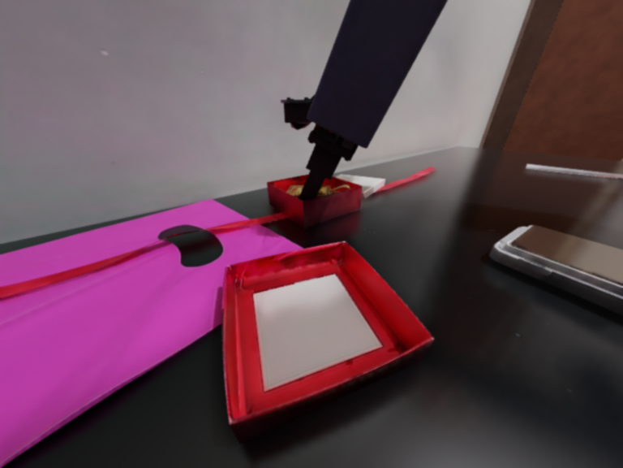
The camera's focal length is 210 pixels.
**Question:** Planning a pinch grasp: is the red box lid near <302, 336> narrower than the 100 millimetres finger gap?
**Answer:** yes

**Question:** Taking depth into account, what's the distance between the silver digital scale near <601, 274> and the silver strip near <600, 174>, in mm? Don't use digits.
**Answer:** four hundred twelve millimetres

